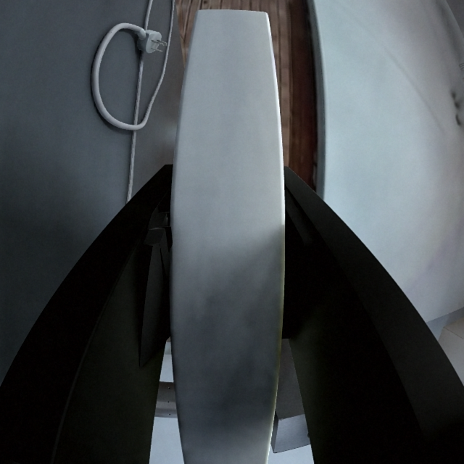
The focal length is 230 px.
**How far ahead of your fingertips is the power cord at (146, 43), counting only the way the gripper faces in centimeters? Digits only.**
27.2

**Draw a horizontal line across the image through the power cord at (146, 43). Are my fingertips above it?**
no

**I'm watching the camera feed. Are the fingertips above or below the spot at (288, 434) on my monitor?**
above

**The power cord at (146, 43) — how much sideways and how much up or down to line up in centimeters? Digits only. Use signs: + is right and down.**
(-11.0, -14.1)

